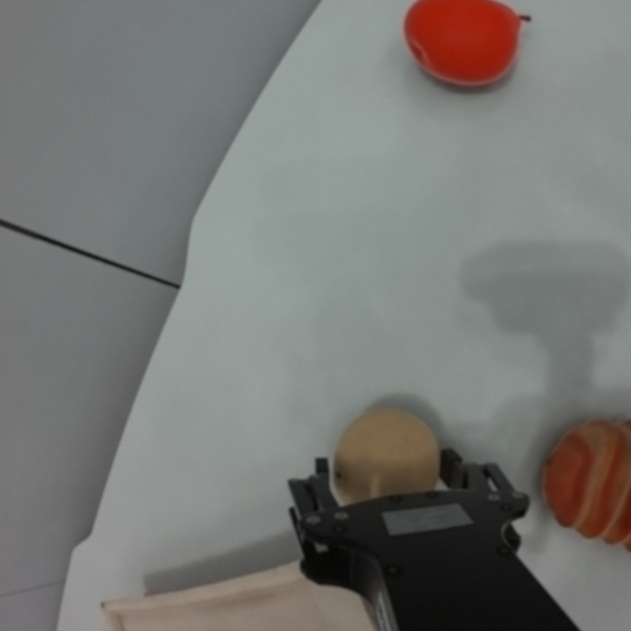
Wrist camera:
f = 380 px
Let me know the depth of the spot at pixel (x=597, y=438). In centimetres, please. Leave out the unit. 14.9
Let me know the depth of the spot at pixel (x=541, y=585). In centimetres, please. Leave out the unit. 7.4
Let me know the depth of the spot at pixel (x=44, y=504). In centimetres, please. Leave out the unit. 28.1
Let me know the depth of the spot at pixel (x=386, y=116). In centimetres, please. Leave out the unit. 26.0
Let me know the depth of the spot at pixel (x=601, y=514). In centimetres, please. Leave out the unit. 13.7
